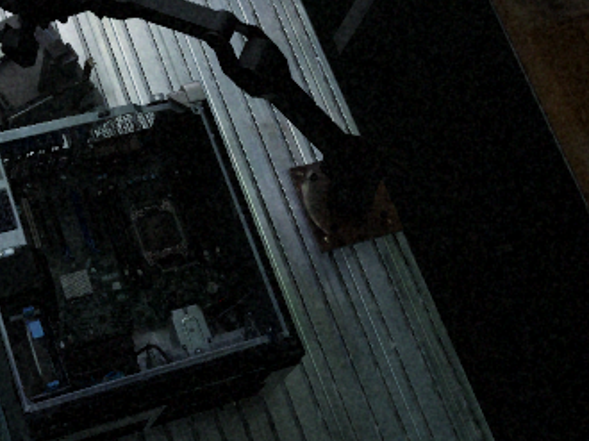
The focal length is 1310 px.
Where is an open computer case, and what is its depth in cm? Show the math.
Pixel: (163, 286)
Endpoints: (72, 116), (166, 423)
Size in the image = sqrt((166 - 72)^2 + (423 - 116)^2) = 321 px
Actual size ≈ 47.2 cm
Depth = focal length * actual size / size in the image = 1310 * 47.2 / 321 = 192.6 cm
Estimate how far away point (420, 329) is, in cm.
212.9
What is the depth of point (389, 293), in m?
2.149
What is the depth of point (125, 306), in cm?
202.0
